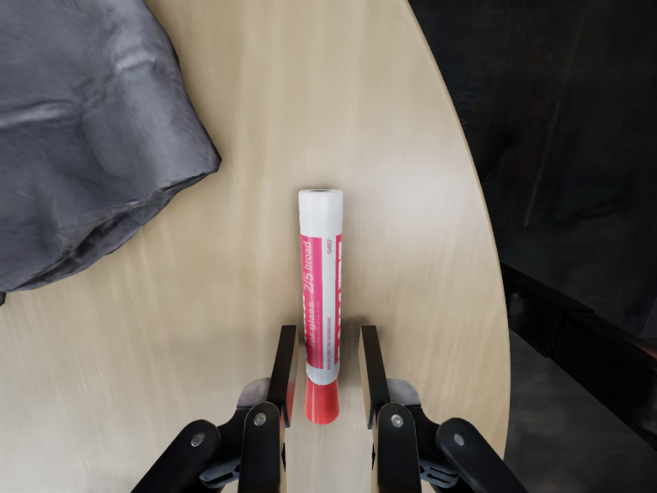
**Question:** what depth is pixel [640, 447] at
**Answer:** 115cm

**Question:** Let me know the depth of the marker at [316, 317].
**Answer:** 11cm

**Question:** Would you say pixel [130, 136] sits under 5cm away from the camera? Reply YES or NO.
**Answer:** NO

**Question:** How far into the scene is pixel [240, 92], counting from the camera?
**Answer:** 11cm

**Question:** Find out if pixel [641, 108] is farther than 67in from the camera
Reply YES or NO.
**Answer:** NO

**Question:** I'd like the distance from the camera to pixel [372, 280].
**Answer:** 13cm

